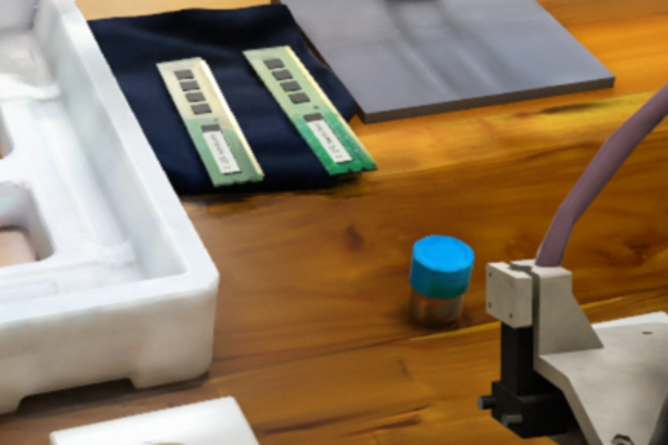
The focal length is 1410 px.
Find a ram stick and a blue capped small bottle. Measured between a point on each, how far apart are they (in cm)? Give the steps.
Ram stick: pixel (302, 101), depth ≈ 82.2 cm
Blue capped small bottle: pixel (444, 312), depth ≈ 68.1 cm
Gap in the image plane ≈ 13.4 cm
Depth gap = 82.2 - 68.1 = 14.1 cm
Straight-line distance = sqrt(gap in the image plane^2 + depth gap^2) = sqrt(13.4^2 + 14.1^2) = 19.5 cm
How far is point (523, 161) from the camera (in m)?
0.817
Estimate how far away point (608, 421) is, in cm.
36.9
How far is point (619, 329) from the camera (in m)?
0.425
